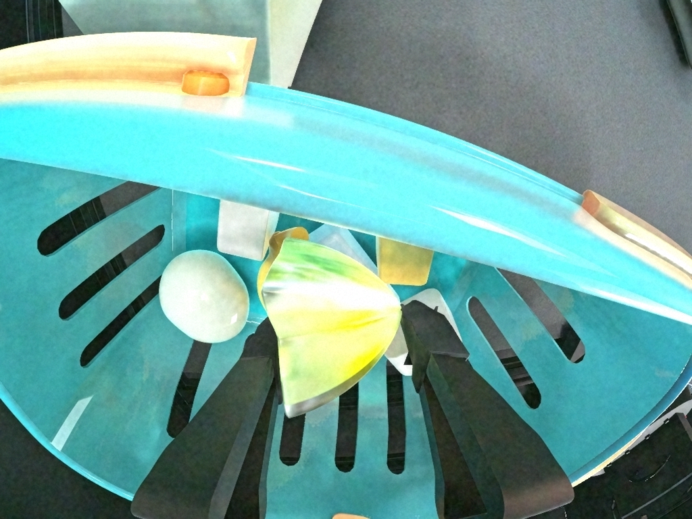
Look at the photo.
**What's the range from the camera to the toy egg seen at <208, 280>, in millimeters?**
148 mm

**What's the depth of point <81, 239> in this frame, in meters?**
0.097 m

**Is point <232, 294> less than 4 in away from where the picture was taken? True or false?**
false

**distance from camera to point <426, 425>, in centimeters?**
9.2 cm

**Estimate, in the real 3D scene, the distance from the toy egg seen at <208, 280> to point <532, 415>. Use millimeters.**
173 mm

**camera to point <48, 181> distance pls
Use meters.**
0.070 m

